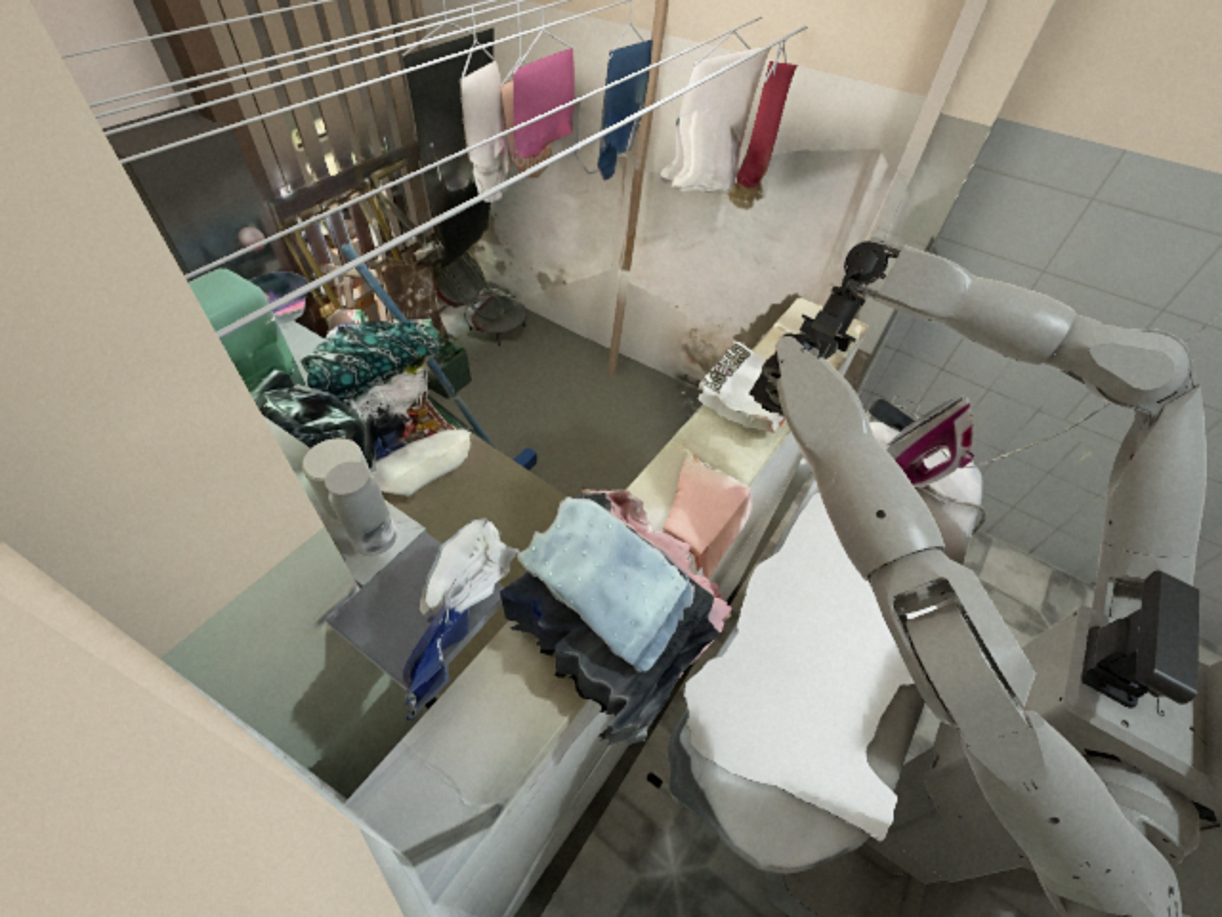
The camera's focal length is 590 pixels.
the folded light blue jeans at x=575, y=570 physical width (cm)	12
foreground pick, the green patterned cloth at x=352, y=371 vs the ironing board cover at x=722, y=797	ironing board cover
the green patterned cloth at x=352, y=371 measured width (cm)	16
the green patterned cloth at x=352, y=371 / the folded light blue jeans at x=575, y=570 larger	green patterned cloth
